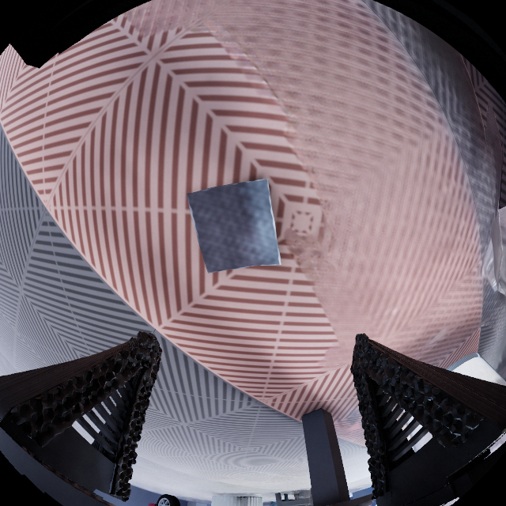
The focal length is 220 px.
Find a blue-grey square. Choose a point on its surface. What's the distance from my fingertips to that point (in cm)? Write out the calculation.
Where the fingertips would meet: pixel (254, 351), depth ≈ 9.2 cm
Blue-grey square: pixel (246, 236), depth ≈ 18.8 cm
Ahead = object depth - fingertip depth = 18.8 - 9.2 = 9.6 cm
Right of the fingertips ≈ -0.6 cm
Down from the fingertips ≈ -5.8 cm
Distance = √(ahead² + right² + down²) = √(9.6² + (-0.6)² + (-5.8)²) = 11.2 cm
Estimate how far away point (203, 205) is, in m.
0.18
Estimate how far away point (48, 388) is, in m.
0.03
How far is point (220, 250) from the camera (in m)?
0.19
